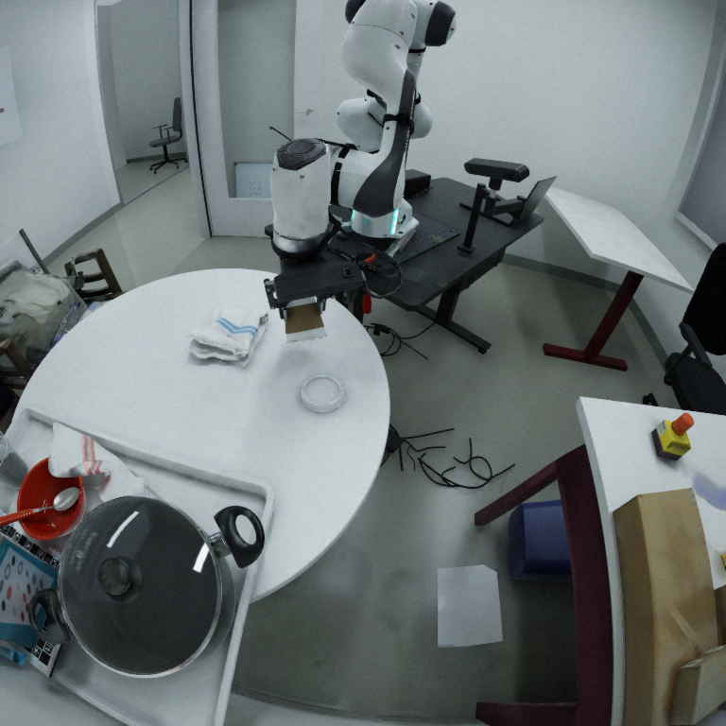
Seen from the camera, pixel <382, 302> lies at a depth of two hundred seventeen centimetres.
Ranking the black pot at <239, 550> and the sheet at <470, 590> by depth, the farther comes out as the sheet.
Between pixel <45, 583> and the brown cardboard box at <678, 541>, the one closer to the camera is pixel <45, 583>.
